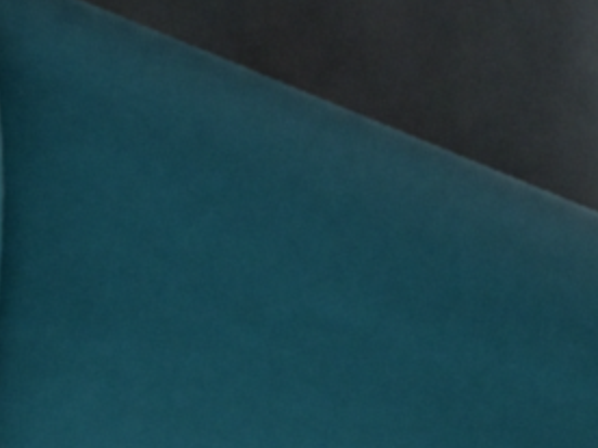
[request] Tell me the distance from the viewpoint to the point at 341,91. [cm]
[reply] 130.6
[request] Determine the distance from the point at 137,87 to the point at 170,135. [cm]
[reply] 2.0
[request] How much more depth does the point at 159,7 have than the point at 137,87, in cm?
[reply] 59.1
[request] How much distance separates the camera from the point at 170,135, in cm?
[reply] 86.5
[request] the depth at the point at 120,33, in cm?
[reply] 90.4
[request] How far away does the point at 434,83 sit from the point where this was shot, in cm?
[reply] 124.7
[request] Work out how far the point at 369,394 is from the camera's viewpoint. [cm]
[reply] 87.5
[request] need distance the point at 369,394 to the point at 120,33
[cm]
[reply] 14.3
